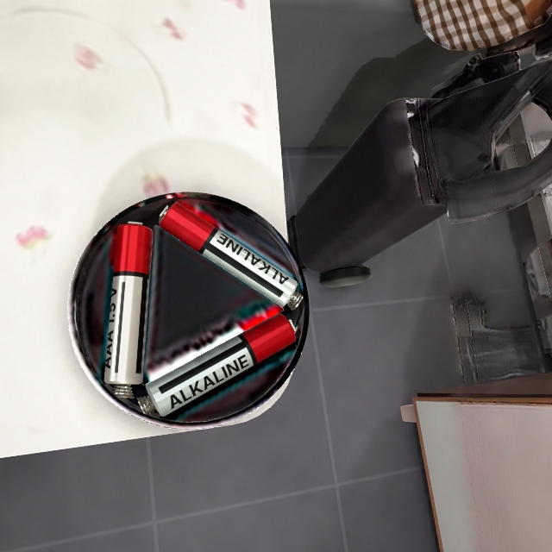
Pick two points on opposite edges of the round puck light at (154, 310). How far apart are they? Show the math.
True size ≈ 6.7 cm
Endpoints: (67, 310), (309, 310)
Size in pixels = 309 − 67 = 242 px
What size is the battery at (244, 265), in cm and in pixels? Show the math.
True size ≈ 4.3 cm
Endpoints: (164, 212), (291, 296)
Size in pixels = √((291 − 164)² + (296 − 212)²) = 152 px
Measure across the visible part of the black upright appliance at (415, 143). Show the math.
True size ≈ 23.3 cm
Endpoints: (394, 100), (456, 223)
Size in pixels = √((456 − 394)² + (223 − 100)²) = 138 px
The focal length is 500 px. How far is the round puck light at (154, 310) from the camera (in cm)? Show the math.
Distance from the camera = focal length × true size / size in pixels = 500 × 6.7 / 242 = 13.8 cm
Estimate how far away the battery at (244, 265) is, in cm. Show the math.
Distance from the camera = focal length × true size / size in pixels = 500 × 4.3 / 152 = 14.1 cm
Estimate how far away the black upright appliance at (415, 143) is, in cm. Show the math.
Distance from the camera = focal length × true size / size in pixels = 500 × 23.3 / 138 = 84.4 cm
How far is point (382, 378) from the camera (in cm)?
135.7
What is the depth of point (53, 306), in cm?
14.8
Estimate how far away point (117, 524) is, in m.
1.12
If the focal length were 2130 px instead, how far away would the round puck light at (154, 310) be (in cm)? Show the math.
Distance from the camera = focal length × true size / size in pixels = 2130 × 6.7 / 242 = 59.0 cm
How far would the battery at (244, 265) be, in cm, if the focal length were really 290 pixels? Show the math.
Distance from the camera = focal length × true size / size in pixels = 290 × 4.3 / 152 = 8.2 cm
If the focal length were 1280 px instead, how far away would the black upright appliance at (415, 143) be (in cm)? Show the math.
Distance from the camera = focal length × true size / size in pixels = 1280 × 23.3 / 138 = 216.1 cm
